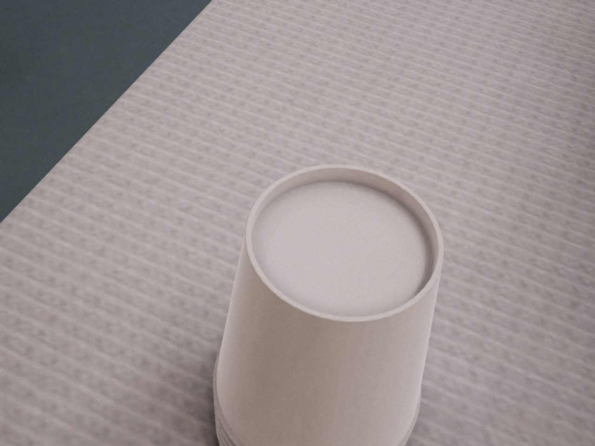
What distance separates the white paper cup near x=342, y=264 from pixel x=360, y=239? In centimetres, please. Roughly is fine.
around 1 cm

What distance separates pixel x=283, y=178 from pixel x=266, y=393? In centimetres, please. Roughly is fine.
around 6 cm

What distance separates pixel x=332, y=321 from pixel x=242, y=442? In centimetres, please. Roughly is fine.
around 8 cm

